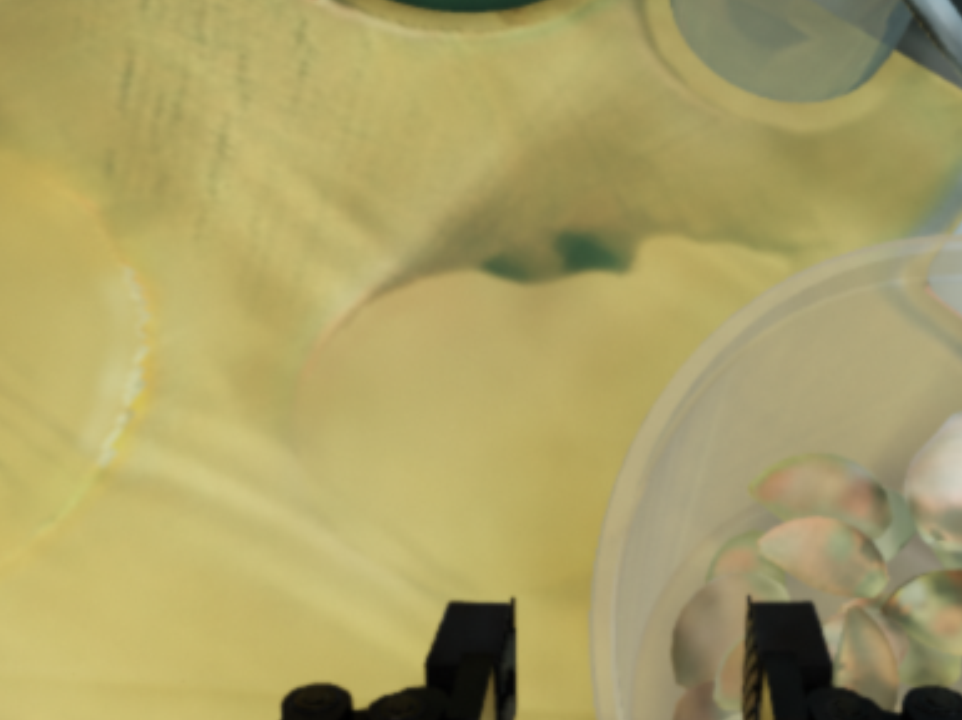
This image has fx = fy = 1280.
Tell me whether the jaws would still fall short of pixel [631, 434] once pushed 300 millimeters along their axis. No.
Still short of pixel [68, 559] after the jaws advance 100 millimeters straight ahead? No.
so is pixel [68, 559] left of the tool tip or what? Yes.
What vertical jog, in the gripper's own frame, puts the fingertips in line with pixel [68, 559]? Down by 23 millimeters.
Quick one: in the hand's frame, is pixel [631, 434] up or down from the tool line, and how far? Down by 11 millimeters.
